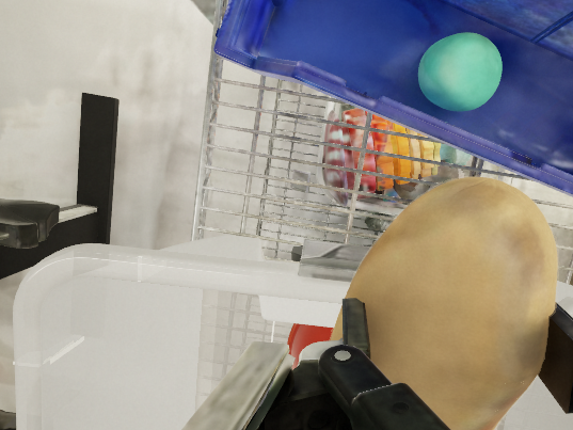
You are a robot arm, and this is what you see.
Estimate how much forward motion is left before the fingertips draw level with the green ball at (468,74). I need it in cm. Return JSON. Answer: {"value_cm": 25.3}
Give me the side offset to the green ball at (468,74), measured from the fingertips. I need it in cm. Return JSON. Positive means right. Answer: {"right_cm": 6.4}
